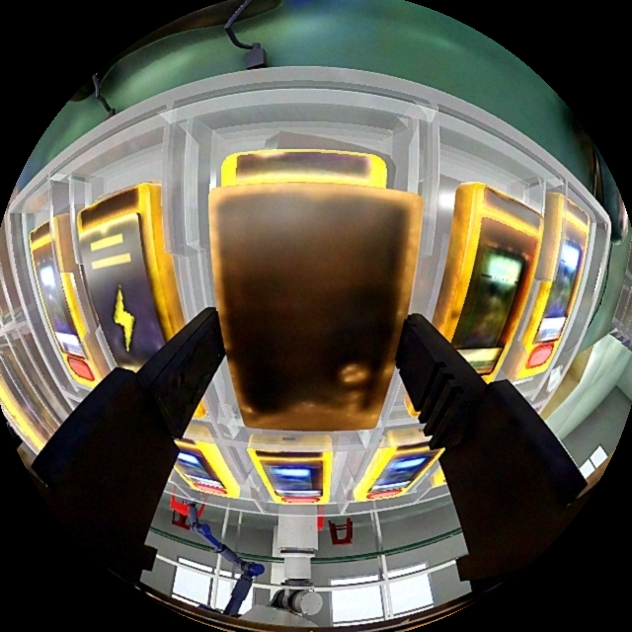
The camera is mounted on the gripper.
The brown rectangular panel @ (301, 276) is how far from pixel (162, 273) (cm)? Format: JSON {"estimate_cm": 6.6}
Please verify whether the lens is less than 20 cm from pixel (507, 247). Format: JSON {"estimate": true}
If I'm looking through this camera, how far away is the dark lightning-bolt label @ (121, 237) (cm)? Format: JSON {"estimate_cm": 6.6}
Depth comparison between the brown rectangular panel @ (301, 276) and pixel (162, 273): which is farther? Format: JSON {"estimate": "pixel (162, 273)"}
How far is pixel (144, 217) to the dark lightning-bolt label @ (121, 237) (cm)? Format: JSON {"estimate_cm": 1.4}
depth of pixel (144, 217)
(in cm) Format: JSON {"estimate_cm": 6.7}
